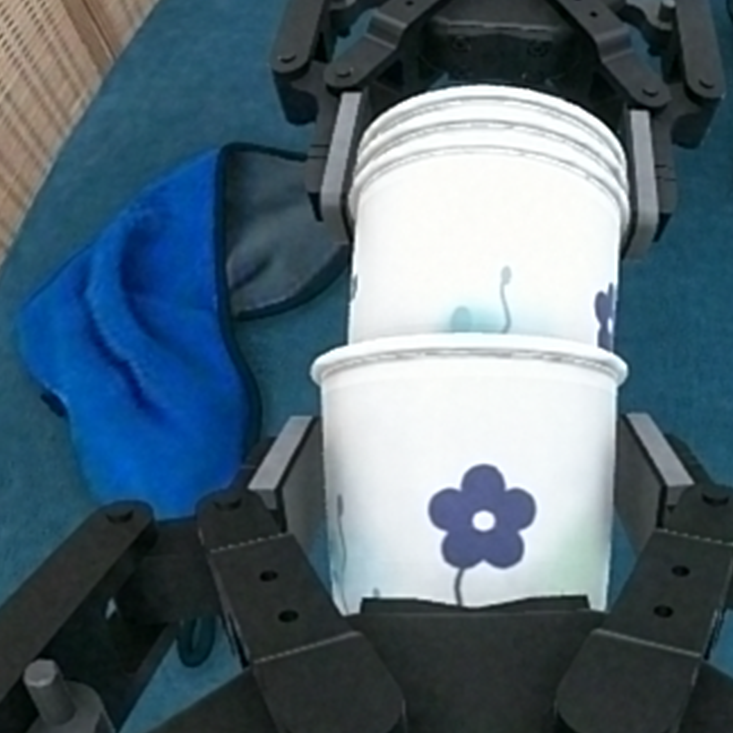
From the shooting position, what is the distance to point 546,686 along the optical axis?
2.74 inches

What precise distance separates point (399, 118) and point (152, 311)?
10.74 inches

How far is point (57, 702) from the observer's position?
0.073m

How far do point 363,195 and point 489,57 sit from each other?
2.92 inches

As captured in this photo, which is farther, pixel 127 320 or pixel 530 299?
pixel 127 320

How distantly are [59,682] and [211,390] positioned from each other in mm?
301

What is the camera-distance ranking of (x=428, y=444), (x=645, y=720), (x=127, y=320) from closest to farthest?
1. (x=645, y=720)
2. (x=428, y=444)
3. (x=127, y=320)

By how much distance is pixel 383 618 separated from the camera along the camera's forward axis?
0.277 feet

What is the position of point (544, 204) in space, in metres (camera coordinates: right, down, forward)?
(0.036, -0.033, 0.132)

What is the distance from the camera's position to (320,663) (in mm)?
66

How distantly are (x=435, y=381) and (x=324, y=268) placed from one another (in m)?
0.288

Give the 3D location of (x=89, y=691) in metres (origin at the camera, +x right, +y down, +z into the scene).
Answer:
(-0.039, 0.043, 0.080)

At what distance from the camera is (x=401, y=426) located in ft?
0.399

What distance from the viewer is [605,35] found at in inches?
6.61

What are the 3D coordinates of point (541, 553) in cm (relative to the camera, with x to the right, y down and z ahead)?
(3.0, 3.4, 11.5)

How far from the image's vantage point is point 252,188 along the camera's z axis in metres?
0.428

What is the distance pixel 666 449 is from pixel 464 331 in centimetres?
4.6

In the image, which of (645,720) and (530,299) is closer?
(645,720)

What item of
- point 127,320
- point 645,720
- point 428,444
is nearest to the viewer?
point 645,720

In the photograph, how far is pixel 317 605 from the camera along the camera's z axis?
3.11 inches

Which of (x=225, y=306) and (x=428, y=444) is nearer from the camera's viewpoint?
(x=428, y=444)

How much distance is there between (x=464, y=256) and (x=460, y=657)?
0.257 ft

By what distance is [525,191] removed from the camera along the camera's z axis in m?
0.132
